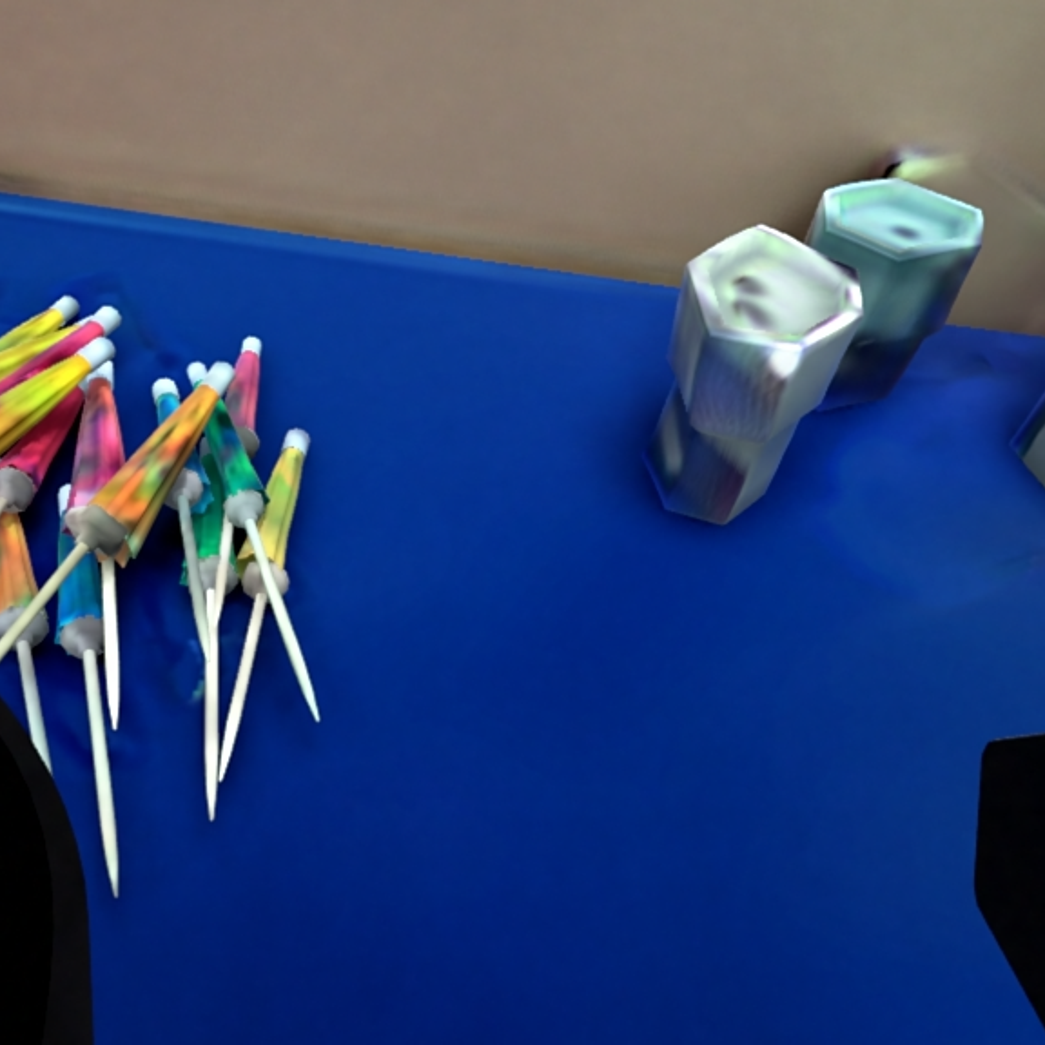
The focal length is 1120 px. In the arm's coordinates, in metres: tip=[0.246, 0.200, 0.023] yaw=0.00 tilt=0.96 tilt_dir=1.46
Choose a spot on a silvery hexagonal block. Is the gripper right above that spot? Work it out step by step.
Silvery hexagonal block: at (741, 419)
Going straight down, the gripper lands: below the image
Offset right in the image ≈ 0.078 m
Offset up in the image ≈ 0.138 m
Image right, in the arm's axes = (cos(yaw), sin(yaw)) = (cos(0.00), sin(0.00)) = (1.000, 0.000)
Image up, in the arm's axes = (-sin(yaw), cos(yaw)) = (0.000, 1.000)
Move = offset right × image right + offset up × image up = 0.078 × (1.000, 0.000) + 0.138 × (0.000, 1.000) = (0.078, 0.138) m
Target = tip + move = (0.246, 0.200) + (0.078, 0.138) = (0.324, 0.338) m
Length of the move = √(0.078² + 0.138²) = 0.159 m
Lined up (within 0.02 m)? 0.159 ≥ 0.02, so no
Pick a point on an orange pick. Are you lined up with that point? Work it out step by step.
Orange pick: at (107, 534)
Going straight down, the gripper lands: below the image
Offset right in the image ≈ -0.044 m
Offset up in the image ≈ 0.089 m
Image right, in the arm's axes = (cos(yaw), sin(yaw)) = (cos(0.00), sin(0.00)) = (1.000, 0.000)
Image up, in the arm's axes = (-sin(yaw), cos(yaw)) = (0.000, 1.000)
Move = offset right × image right + offset up × image up = -0.044 × (1.000, 0.000) + 0.089 × (0.000, 1.000) = (-0.044, 0.089) m
Target = tip + move = (0.246, 0.200) + (-0.044, 0.089) = (0.202, 0.289) m
Length of the move = √((-0.044)² + 0.089²) = 0.099 m
Lined up (within 0.02 m)? 0.099 ≥ 0.02, so no
